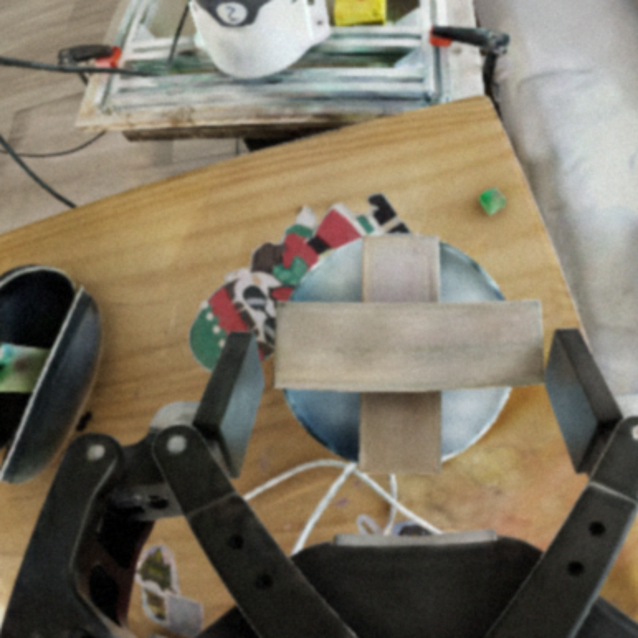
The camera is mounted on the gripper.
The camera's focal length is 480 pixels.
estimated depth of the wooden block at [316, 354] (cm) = 13.2
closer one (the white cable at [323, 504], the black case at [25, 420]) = white cable
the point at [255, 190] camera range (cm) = 32.5
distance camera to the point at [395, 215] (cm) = 30.9
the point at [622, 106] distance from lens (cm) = 85.4
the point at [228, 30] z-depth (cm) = 46.1
